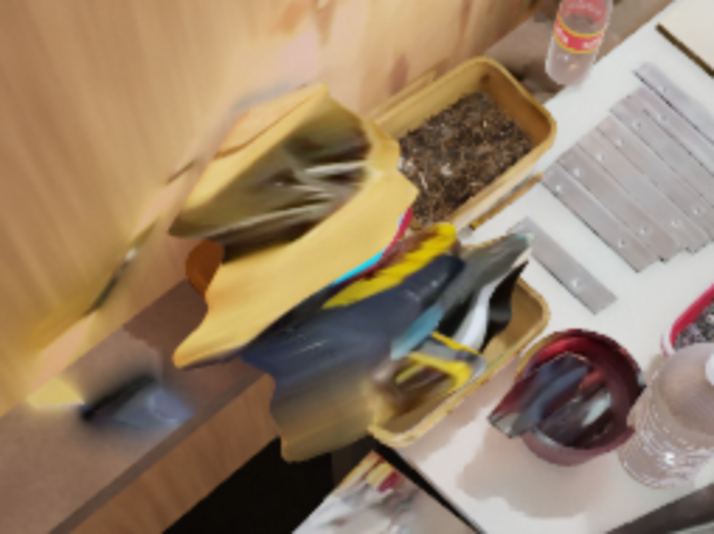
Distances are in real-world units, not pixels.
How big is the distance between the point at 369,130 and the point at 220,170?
0.14m

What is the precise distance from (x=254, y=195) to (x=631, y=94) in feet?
1.62

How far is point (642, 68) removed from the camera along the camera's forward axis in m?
1.26

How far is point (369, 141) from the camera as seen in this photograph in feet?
3.27

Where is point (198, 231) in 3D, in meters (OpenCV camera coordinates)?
(-0.144, -0.031, 1.006)

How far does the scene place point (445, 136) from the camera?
1180mm

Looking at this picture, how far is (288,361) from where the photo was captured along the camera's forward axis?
102.1cm

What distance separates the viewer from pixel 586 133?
1.22 metres

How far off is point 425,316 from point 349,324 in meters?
0.07

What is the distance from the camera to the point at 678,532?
101.4 cm

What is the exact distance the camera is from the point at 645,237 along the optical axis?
45.69 inches

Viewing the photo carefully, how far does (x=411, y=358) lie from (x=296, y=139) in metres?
0.23

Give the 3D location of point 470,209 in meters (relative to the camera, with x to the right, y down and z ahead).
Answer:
(0.116, -0.059, 1.102)

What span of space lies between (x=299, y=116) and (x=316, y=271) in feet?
0.48

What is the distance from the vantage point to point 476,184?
115.3 cm

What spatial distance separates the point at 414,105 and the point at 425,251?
0.20m

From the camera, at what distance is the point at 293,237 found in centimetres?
96.1

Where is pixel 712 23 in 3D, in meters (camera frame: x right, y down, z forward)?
(0.424, -0.291, 1.282)
